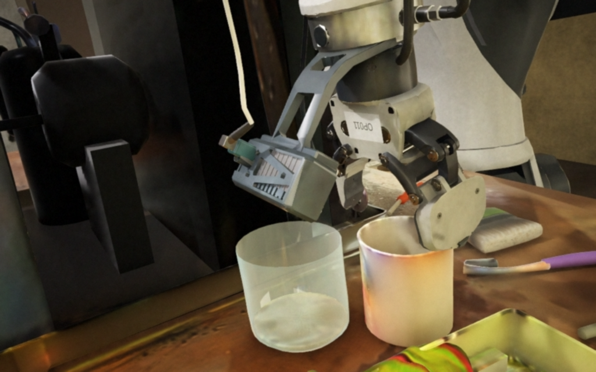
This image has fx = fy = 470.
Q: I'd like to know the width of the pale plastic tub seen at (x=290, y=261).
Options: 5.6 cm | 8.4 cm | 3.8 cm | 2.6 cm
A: 8.4 cm
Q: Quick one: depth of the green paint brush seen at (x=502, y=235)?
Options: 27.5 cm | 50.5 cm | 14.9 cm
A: 50.5 cm
